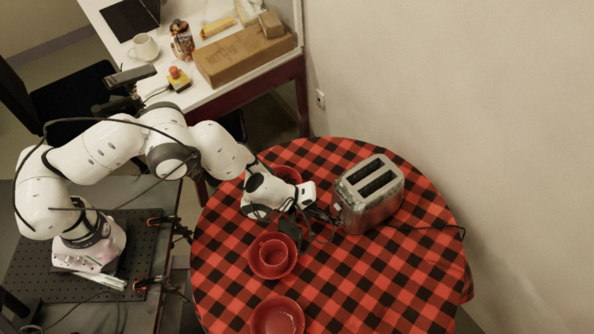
| the cream container at (144, 50) est. width | 11 centimeters |
| the emergency stop button at (176, 75) distance to camera | 181 centimeters |
| object width the red mug at (276, 262) | 9 centimeters |
